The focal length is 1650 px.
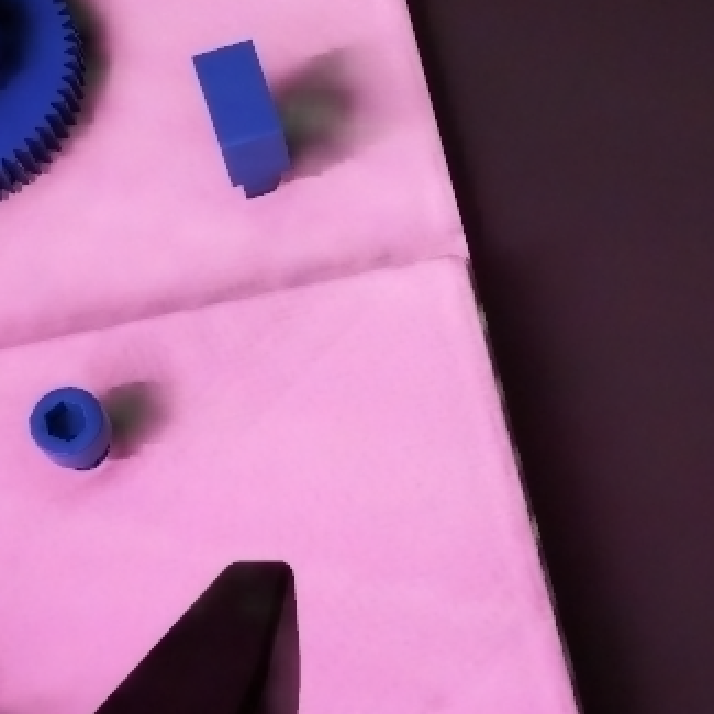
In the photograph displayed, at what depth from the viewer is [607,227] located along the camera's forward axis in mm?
335

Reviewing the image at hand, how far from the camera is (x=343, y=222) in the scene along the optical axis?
0.332 meters

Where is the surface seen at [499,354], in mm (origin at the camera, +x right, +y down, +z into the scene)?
(28, 0, 326)

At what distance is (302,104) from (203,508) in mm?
92

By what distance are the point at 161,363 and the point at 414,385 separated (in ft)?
0.154

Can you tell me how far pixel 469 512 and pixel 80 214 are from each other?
0.103 m

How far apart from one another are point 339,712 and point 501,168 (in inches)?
4.71

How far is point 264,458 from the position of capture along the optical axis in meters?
0.301

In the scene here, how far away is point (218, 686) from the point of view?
3.69 inches

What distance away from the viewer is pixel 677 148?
34.0 cm

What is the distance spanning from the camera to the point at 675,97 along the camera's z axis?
0.344 meters

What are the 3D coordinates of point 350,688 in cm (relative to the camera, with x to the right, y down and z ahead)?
(-0.1, 5.7, 28.5)

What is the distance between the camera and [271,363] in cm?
30.8

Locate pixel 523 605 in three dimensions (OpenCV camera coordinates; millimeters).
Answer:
(29, 43, 288)

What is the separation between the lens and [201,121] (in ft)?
1.122

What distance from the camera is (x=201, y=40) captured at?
1.145 feet
